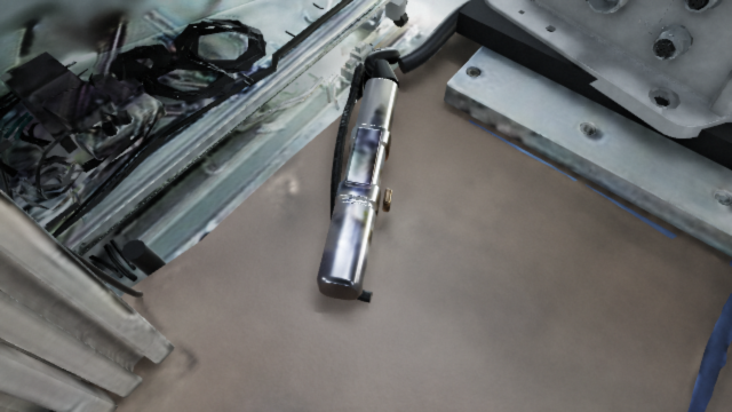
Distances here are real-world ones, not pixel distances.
(1) Judging from the image, how far is pixel (494,234) from pixel (671,116)? No need to be exact.
Solution: Somewhere around 12 cm.
(2) Depth of pixel (594,204) from the viewer? No need to be exact.
Solution: Depth: 28 cm.
(3) How far apart, point to point, are pixel (594,204) and pixel (342,92)? No need to be exact.
Solution: It comes to 124 cm.
(4) checking depth order, pixel (681,112) or pixel (342,92) nearer the camera?
Solution: It looks like pixel (681,112) is nearer.
(5) What's the straight distance from pixel (518,110) over to pixel (590,24)? No need to be exact.
Solution: ~7 cm
(6) How much distance separates the camera from pixel (590,24)? No need to be exact.
Solution: That's 30 cm.
(7) distance camera pixel (494,234)
No need to be exact.
Solution: I'd estimate 27 cm.
(8) How far does the camera sit from pixel (518,110)? No need to be exact.
Solution: 30 cm, roughly.
